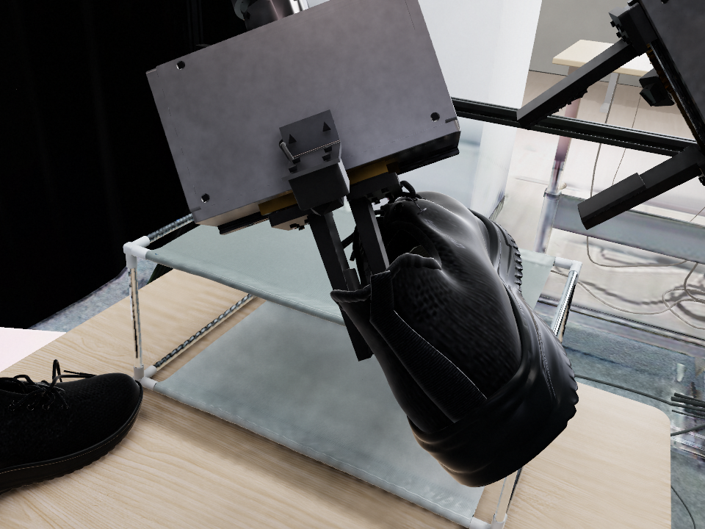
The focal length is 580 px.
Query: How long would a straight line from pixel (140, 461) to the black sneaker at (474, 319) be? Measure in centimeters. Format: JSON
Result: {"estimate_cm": 51.4}
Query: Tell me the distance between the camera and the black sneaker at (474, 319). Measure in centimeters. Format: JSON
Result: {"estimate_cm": 26.3}
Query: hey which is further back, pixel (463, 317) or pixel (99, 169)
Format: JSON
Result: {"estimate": "pixel (99, 169)"}
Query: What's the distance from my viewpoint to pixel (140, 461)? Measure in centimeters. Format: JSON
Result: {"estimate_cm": 64.6}
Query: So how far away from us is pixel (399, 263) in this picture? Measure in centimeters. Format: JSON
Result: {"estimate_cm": 24.3}
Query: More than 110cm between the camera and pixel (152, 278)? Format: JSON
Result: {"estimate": true}
